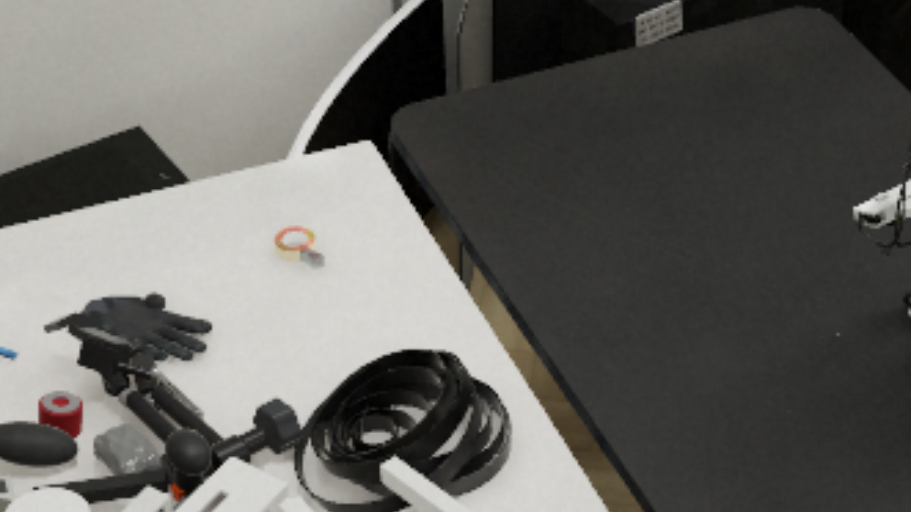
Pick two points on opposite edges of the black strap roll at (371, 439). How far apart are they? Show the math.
Physical size ~ 26.0 cm
Endpoints: (295, 461), (503, 402)
Apparent size = sqrt((503 - 295)**2 + (461 - 402)**2) = 216 px
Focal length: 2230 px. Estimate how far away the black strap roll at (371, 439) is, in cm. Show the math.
Distance = focal length * physical size / apparent size = 2230 * 26.0 / 216 = 268.4 cm
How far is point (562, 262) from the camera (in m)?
2.868
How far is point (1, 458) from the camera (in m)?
2.618
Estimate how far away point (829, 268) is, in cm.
284.8
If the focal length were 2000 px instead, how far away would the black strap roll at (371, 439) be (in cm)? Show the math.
Distance = focal length * physical size / apparent size = 2000 * 26.0 / 216 = 240.7 cm
